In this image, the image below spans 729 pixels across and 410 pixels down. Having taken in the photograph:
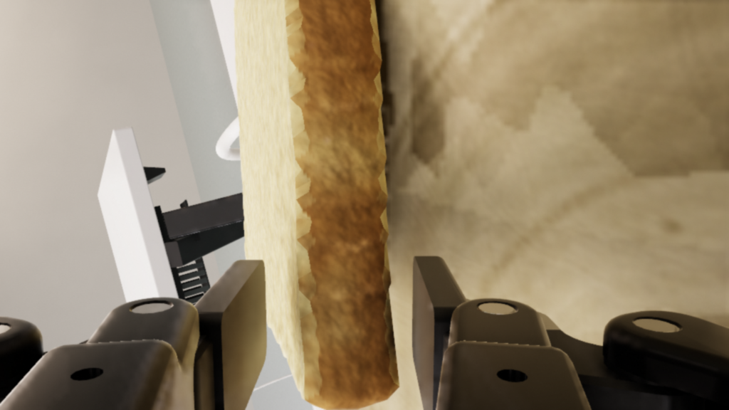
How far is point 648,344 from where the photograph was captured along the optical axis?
67mm

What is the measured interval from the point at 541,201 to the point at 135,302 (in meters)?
0.077

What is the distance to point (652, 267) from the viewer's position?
0.102 meters

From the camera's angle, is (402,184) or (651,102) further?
(402,184)

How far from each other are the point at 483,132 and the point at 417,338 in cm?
4.4

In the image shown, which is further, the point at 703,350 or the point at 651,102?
the point at 651,102

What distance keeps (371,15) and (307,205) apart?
1.62 inches

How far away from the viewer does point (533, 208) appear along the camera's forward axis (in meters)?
0.119

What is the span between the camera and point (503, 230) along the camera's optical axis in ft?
0.421

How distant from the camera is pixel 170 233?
0.770m

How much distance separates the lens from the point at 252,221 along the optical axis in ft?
0.616

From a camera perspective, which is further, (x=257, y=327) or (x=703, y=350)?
(x=257, y=327)

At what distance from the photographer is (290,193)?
0.123m

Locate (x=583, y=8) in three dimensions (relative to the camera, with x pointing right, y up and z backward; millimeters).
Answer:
(34, 31, -92)

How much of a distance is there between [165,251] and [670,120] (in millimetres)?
793

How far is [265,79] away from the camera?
5.78 inches

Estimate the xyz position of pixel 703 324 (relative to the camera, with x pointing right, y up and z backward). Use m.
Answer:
(0.041, -0.015, -0.071)
